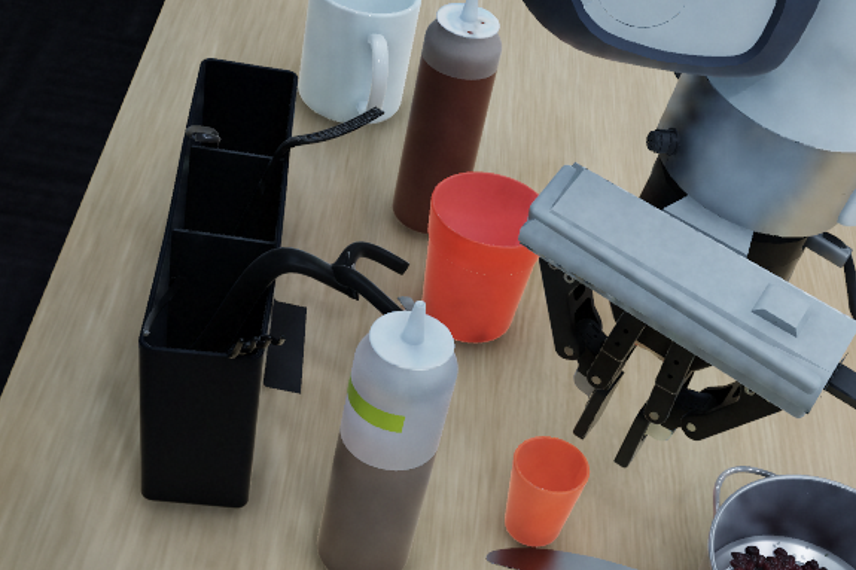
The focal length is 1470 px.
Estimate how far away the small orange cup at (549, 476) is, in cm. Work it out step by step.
Physical span ≈ 5.9 cm
Opposite edges: (540, 546), (555, 437)
Apparent span = sqrt((555 - 540)^2 + (546 - 437)^2) = 110 px
Distance = focal length * physical span / apparent span = 1470 * 5.9 / 110 = 78.8 cm
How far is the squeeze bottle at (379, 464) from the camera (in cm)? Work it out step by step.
Physical span ≈ 4.7 cm
Opposite edges: (335, 454), (430, 476)
Apparent span = sqrt((430 - 335)^2 + (476 - 454)^2) = 98 px
Distance = focal length * physical span / apparent span = 1470 * 4.7 / 98 = 70.5 cm
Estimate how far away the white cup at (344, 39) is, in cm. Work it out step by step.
Physical span ≈ 7.5 cm
Opposite edges: (303, 35), (412, 48)
Apparent span = sqrt((412 - 303)^2 + (48 - 35)^2) = 110 px
Distance = focal length * physical span / apparent span = 1470 * 7.5 / 110 = 100.2 cm
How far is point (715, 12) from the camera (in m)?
0.510
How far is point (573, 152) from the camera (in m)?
1.088
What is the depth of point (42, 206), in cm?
203.7
